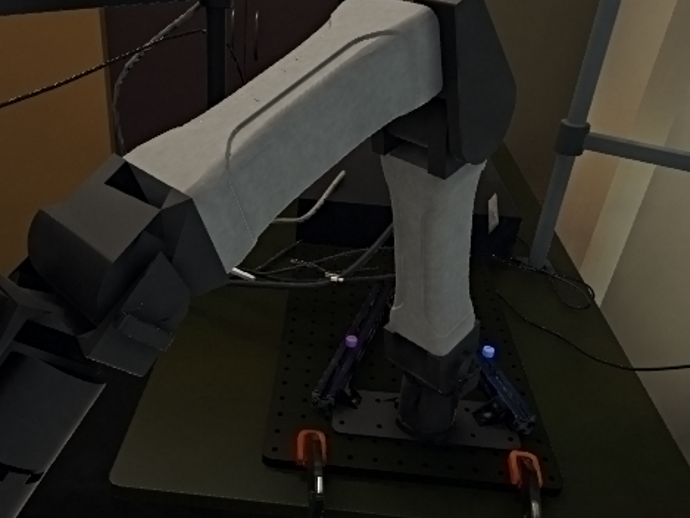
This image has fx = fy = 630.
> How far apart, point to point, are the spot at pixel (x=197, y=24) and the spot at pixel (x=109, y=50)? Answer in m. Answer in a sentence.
A string stretched from the spot at pixel (x=197, y=24) to the spot at pixel (x=109, y=50) would measure 0.27 metres.
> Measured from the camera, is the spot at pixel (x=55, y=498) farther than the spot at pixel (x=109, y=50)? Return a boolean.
false
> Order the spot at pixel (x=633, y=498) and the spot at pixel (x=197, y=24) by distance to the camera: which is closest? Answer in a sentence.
Looking at the spot at pixel (x=633, y=498) and the spot at pixel (x=197, y=24), the camera sits closer to the spot at pixel (x=633, y=498).
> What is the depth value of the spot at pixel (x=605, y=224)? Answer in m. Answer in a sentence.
The z-distance from the camera to the spot at pixel (x=605, y=224) is 1.67 metres.
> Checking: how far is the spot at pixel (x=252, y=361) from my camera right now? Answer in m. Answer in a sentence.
From the viewpoint of this photo, the spot at pixel (x=252, y=361) is 0.76 metres away.
